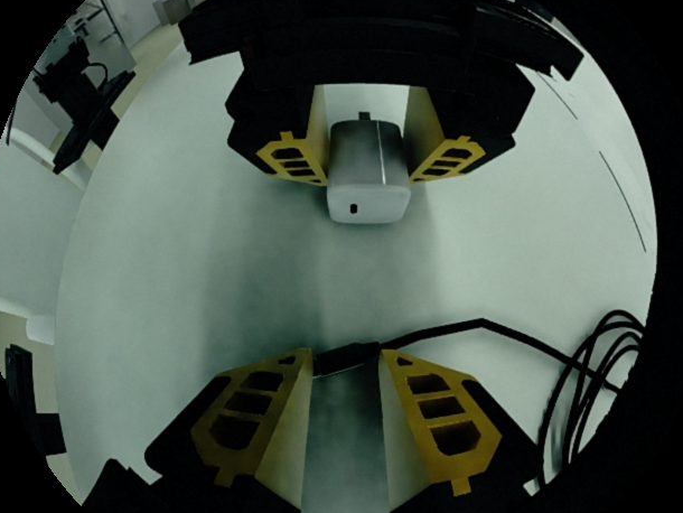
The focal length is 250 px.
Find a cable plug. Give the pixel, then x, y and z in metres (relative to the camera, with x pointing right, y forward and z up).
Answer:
[352, 356], at (0.004, 0.100, -0.042)

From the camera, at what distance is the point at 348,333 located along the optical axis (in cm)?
11.0

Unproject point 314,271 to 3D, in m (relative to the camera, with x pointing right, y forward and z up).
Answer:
(-0.013, 0.121, -0.007)

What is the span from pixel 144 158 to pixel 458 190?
248 millimetres

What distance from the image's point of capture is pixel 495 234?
4.85 inches

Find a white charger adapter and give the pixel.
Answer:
[370, 146]

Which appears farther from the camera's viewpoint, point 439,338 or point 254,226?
point 254,226

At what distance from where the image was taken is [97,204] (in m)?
0.152

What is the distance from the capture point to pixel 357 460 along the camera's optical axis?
0.089 m

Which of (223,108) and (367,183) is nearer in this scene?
(367,183)

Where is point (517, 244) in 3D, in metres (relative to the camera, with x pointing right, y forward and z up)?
(0.101, 0.120, 0.007)

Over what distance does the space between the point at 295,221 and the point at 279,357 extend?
0.074 metres

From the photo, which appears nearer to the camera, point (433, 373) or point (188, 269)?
point (433, 373)

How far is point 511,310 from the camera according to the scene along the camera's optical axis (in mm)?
108

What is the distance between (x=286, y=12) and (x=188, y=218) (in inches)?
5.40

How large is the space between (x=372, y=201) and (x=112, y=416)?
0.209m

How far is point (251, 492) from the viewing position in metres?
0.029

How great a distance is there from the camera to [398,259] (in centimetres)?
12.1

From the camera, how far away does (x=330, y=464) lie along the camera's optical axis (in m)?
0.089
